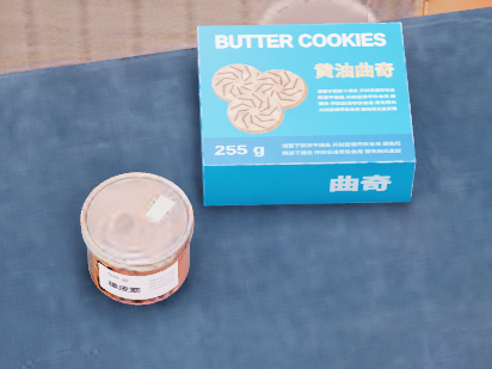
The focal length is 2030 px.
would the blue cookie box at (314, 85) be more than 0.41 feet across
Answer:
yes
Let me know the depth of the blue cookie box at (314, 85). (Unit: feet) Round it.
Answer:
5 feet
